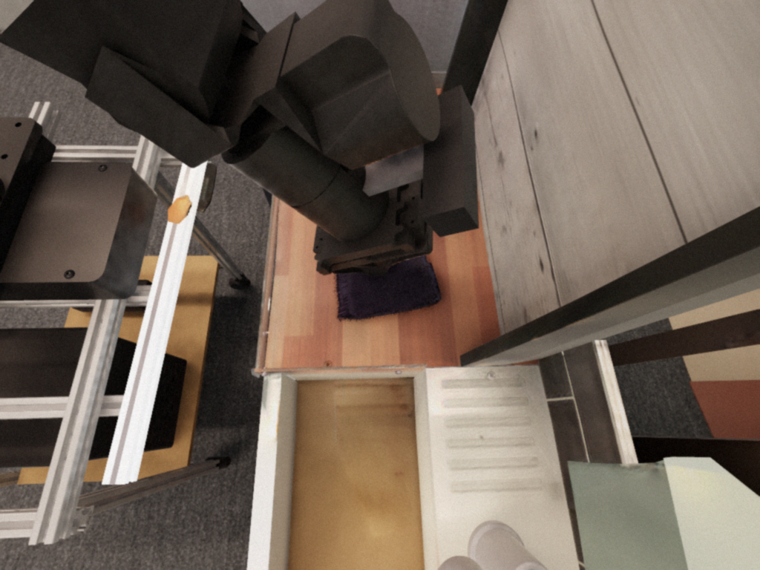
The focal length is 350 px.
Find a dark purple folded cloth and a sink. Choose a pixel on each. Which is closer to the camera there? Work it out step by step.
Dark purple folded cloth: pixel (418, 291), depth ≈ 37.1 cm
Sink: pixel (337, 460), depth ≈ 41.0 cm
Comparison: 37.1 < 41.0
Closer: dark purple folded cloth
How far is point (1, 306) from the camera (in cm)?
39.1
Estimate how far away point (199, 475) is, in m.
0.62
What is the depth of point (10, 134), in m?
0.34
